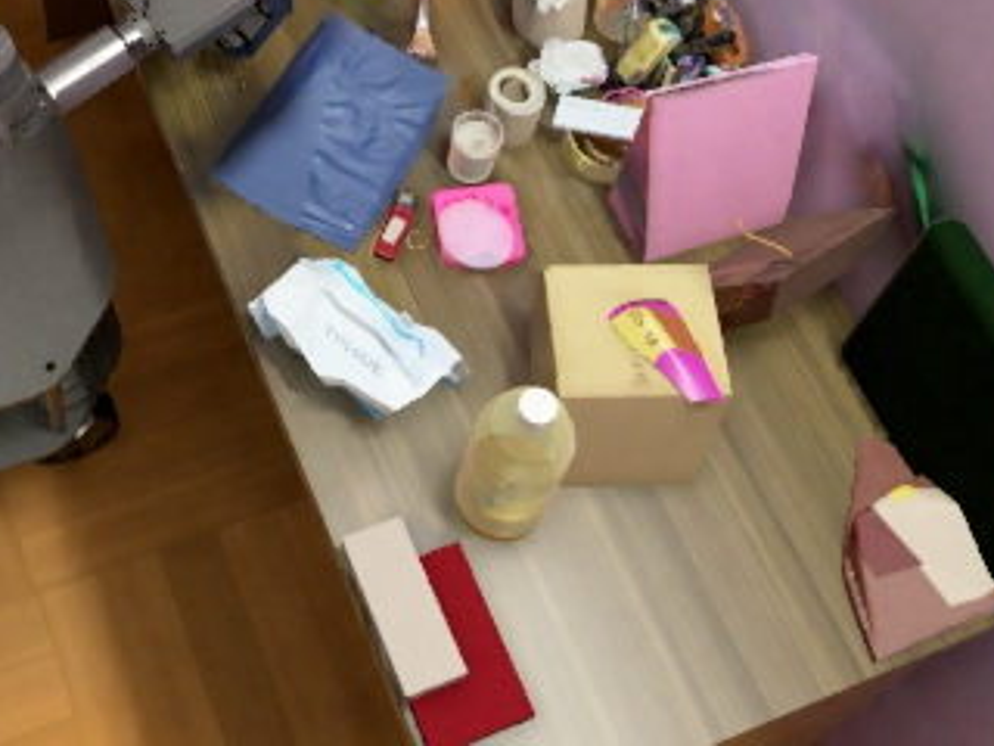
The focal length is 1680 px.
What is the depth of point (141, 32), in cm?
166.3
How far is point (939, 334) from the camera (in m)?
1.483
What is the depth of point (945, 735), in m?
1.766
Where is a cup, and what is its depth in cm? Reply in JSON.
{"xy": [548, 1], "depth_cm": 176.1}
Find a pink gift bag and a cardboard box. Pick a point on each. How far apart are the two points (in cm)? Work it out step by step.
Pink gift bag: at (684, 169), depth ≈ 162.9 cm
Cardboard box: at (629, 436), depth ≈ 153.4 cm
Gap across the image ≈ 25.3 cm
Depth gap = 162.9 - 153.4 = 9.5 cm
Distance = √(gap across the image² + depth gap²) = √(25.3² + 9.5²) = 27.0 cm
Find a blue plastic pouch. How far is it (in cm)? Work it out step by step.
Location: (343, 119)
Edges: (267, 91), (406, 174)
Size in the image = √((406 - 267)² + (174 - 91)²) = 162 px
True size ≈ 17.4 cm
Distance from the camera = focal length · true size / size in the image = 1680 · 17.4 / 162 = 180.4 cm
